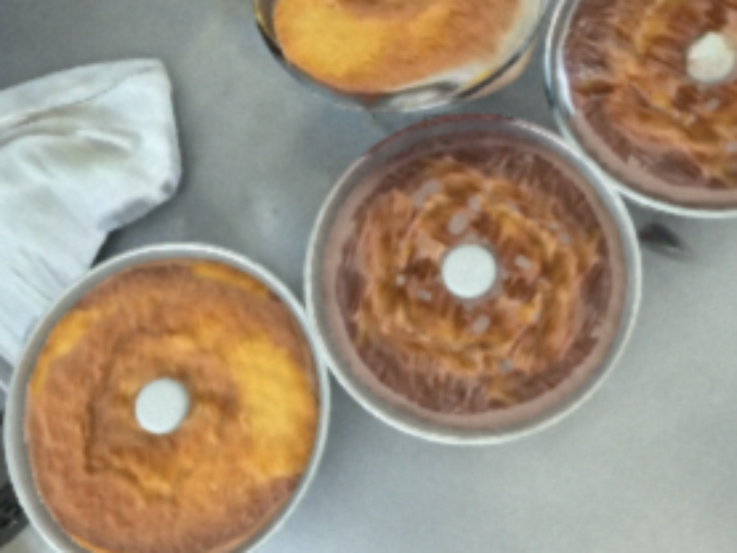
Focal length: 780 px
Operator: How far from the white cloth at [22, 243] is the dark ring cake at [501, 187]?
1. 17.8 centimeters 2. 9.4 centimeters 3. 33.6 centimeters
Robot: 3
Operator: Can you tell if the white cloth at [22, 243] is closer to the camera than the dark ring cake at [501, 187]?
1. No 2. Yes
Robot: 1
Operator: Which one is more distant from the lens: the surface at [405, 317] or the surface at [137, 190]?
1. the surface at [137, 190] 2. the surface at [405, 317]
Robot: 1
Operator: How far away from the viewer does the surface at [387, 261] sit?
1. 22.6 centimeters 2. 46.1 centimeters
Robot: 2
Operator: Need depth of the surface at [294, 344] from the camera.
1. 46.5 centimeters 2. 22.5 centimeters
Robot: 1
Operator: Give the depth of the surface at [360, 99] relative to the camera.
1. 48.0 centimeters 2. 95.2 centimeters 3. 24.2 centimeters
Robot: 1
